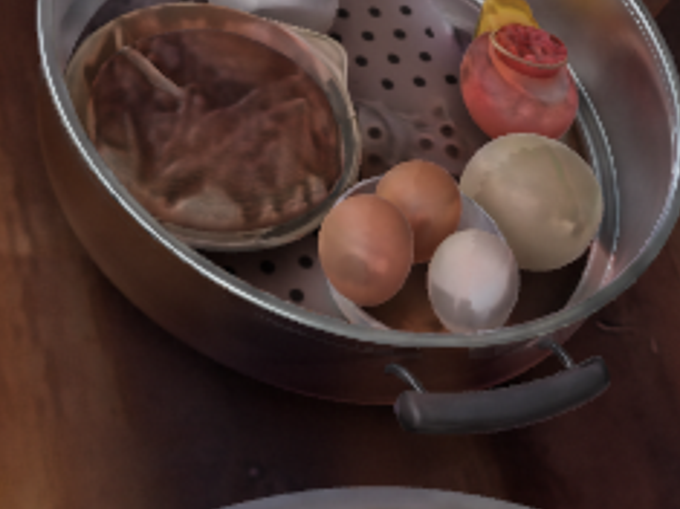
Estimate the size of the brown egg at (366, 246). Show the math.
Actual span ≈ 5.4 cm
Endpoints: (366, 194), (366, 305)
Span in the image = 305 - 194 = 111 px
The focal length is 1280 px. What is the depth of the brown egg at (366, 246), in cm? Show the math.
Distance from the camera = focal length × actual span / span in the image = 1280 × 5.4 / 111 = 62.3 cm
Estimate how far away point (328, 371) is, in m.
0.605
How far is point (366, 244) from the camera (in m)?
0.609
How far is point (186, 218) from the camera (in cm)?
64.9
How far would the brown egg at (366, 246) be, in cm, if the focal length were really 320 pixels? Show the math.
Distance from the camera = focal length × actual span / span in the image = 320 × 5.4 / 111 = 15.6 cm
